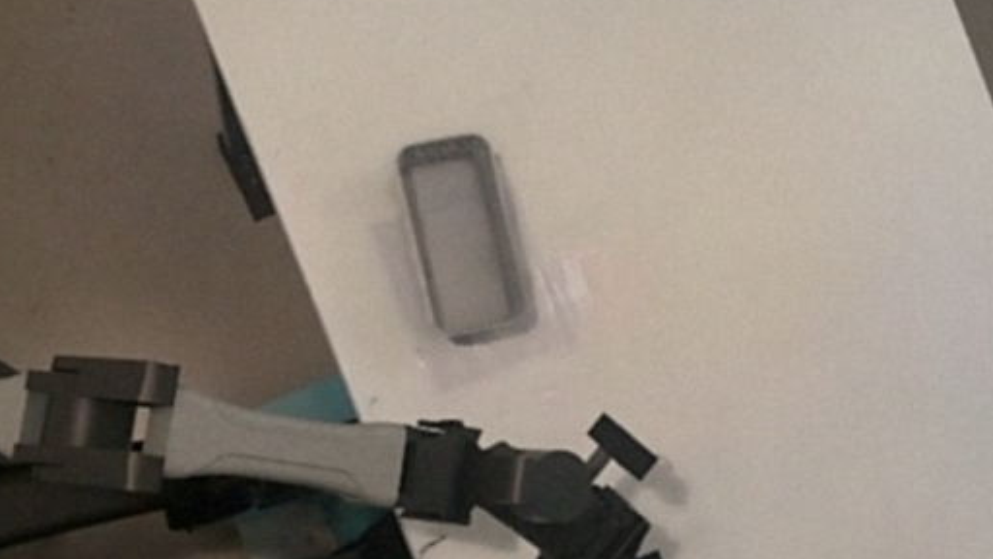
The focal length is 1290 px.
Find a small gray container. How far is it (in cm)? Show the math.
Position in the image: (480, 284)
Edges: (436, 137), (481, 329)
Apparent span = √((481 − 436)² + (329 − 137)²) = 197 px
True span ≈ 18.8 cm
Depth = focal length × true span / apparent span = 1290 × 18.8 / 197 = 123.1 cm
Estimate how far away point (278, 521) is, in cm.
189.2
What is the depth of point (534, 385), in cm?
128.3
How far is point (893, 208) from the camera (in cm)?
141.1
